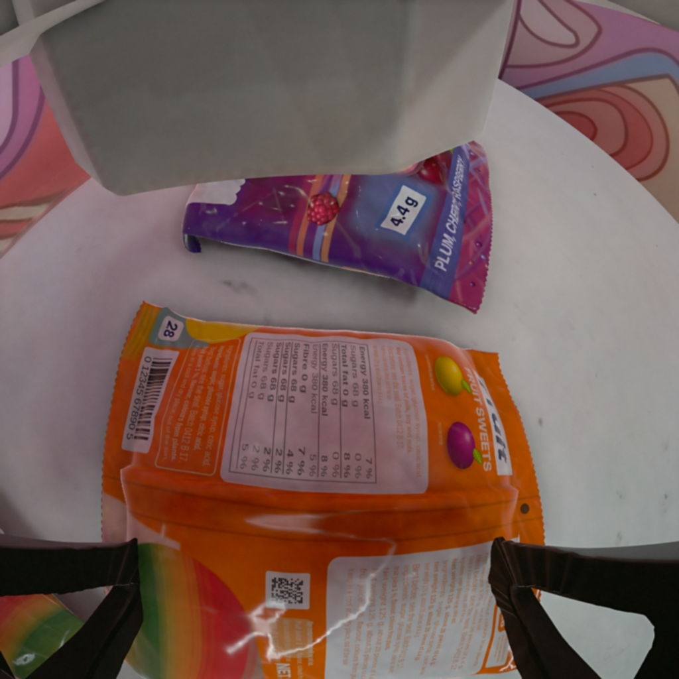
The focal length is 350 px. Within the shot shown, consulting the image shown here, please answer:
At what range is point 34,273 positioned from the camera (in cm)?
14.8

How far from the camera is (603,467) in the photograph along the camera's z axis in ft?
0.380

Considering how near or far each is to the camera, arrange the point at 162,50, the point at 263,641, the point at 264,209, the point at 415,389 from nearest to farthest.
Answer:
the point at 162,50 → the point at 263,641 → the point at 415,389 → the point at 264,209

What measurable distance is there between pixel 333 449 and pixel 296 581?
0.120ft

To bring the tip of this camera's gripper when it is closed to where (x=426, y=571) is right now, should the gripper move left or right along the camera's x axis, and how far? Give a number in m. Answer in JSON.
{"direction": "right", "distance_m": 0.029}

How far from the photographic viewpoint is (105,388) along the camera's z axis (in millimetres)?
126

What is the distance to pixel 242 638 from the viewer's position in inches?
2.46

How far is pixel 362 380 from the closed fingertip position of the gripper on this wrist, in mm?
59

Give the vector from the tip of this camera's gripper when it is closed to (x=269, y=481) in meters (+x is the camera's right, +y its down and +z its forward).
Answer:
(-0.012, -0.030, 0.003)

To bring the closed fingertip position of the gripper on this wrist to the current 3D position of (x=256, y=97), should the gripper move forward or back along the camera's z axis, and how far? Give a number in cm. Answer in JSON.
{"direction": "back", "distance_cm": 6.3}

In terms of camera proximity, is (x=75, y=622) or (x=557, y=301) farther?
(x=557, y=301)

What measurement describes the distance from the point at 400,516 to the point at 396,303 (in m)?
0.088

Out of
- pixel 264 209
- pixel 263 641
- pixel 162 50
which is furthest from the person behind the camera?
pixel 264 209

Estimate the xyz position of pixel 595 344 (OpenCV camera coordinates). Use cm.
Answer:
(12.5, 0.2, 13.7)

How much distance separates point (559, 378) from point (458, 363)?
2.33 inches

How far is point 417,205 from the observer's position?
0.122 metres

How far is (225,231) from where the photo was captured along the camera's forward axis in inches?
5.17

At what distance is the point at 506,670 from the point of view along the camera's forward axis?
7.4cm

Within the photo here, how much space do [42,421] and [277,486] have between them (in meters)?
0.131

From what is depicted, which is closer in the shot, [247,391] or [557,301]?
[247,391]

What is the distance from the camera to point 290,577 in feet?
0.233

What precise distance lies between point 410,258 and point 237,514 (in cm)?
9.6

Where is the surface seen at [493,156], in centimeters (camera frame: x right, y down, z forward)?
(9.7, -11.5, 18.2)

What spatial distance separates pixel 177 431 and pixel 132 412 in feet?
0.085

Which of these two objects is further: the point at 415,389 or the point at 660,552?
the point at 415,389

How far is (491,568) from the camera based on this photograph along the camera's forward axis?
77 millimetres

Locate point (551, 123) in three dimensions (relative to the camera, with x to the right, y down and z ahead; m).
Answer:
(0.173, -0.177, 0.207)
